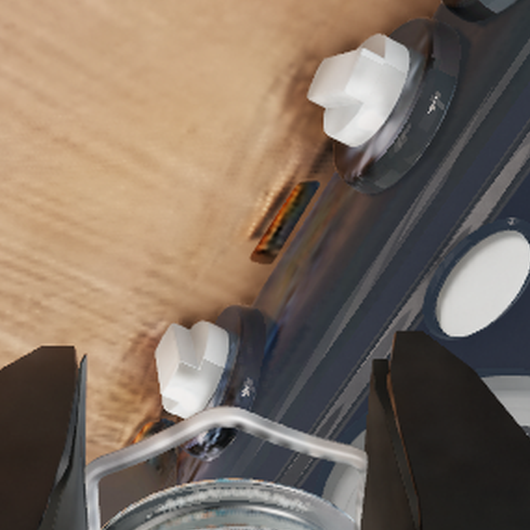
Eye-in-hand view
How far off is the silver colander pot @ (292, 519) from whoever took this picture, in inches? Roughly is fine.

Somewhere near 6 in.

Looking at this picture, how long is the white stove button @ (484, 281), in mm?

It comes to about 28 mm.

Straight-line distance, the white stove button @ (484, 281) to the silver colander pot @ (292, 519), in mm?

Around 77 mm, point to point.

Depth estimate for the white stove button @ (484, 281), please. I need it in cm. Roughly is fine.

Estimated at 20 cm.

